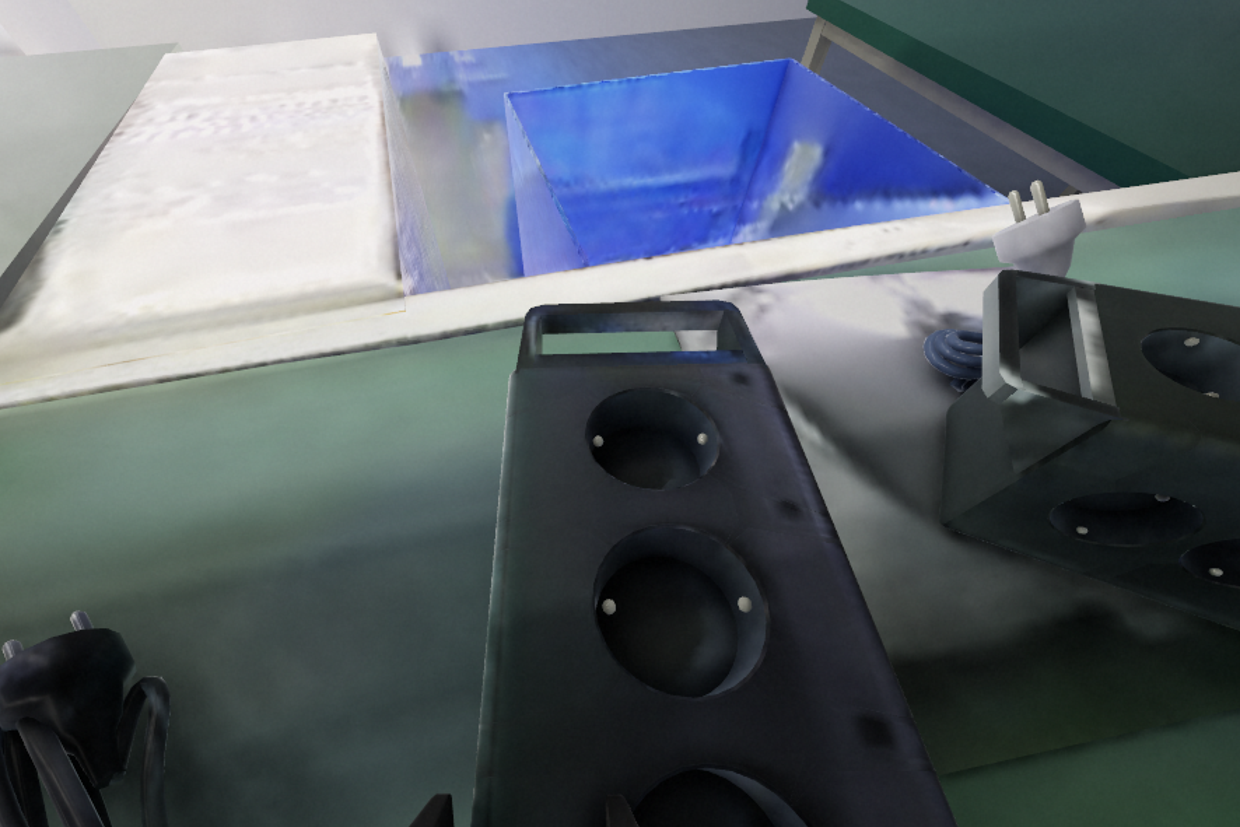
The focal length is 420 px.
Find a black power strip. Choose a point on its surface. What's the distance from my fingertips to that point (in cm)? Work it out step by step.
Where the fingertips would meet: at (530, 816), depth ≈ 7.8 cm
Black power strip: at (1064, 396), depth ≈ 15.7 cm
Ahead = object depth − fingertip depth = 15.7 − 7.8 = 7.9 cm
Right of the fingertips ≈ 19.5 cm
Down from the fingertips ≈ -9.3 cm
Distance = √(ahead² + right² + down²) = √(7.9² + 19.5² + (-9.3)²) = 23.0 cm
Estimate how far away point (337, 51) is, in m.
0.62
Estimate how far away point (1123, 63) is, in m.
0.59
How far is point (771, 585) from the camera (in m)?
0.10
